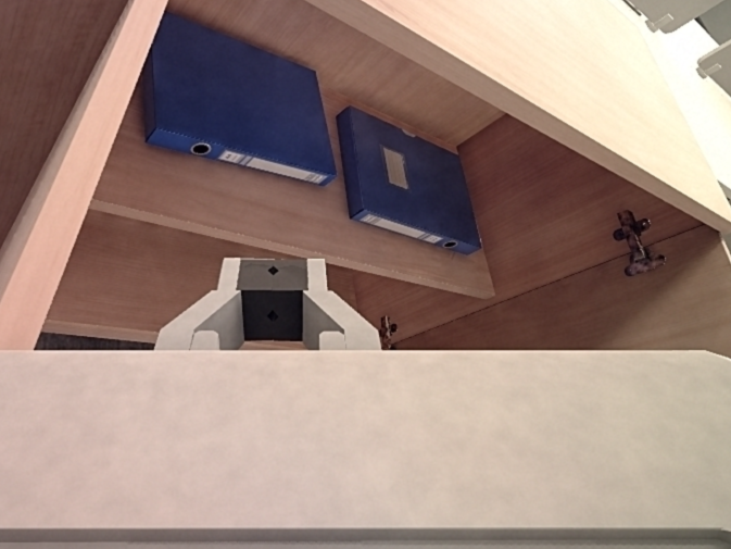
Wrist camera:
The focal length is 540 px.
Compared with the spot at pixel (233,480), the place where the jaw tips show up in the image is higher.
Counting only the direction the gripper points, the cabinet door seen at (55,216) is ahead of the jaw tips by 5.2 centimeters.
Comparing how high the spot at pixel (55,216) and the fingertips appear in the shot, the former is higher.
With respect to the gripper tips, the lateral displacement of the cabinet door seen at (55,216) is 8.7 centimeters left.
